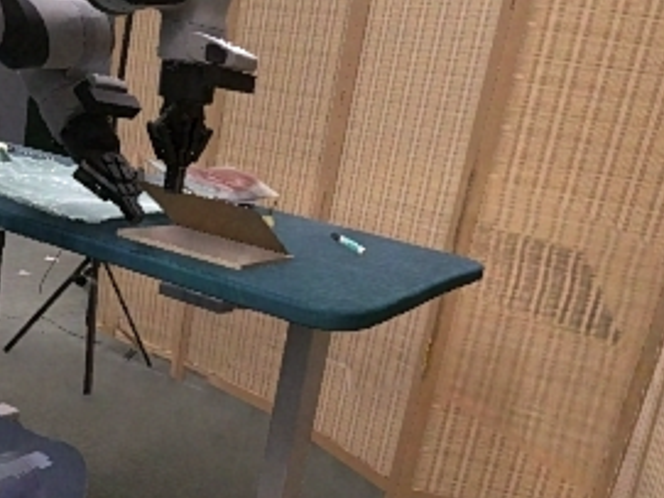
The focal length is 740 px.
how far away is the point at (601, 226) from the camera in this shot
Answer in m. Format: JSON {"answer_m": 1.77}
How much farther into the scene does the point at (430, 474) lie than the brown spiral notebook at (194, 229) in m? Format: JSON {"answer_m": 0.72}
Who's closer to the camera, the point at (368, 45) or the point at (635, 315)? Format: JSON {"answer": "point at (635, 315)"}
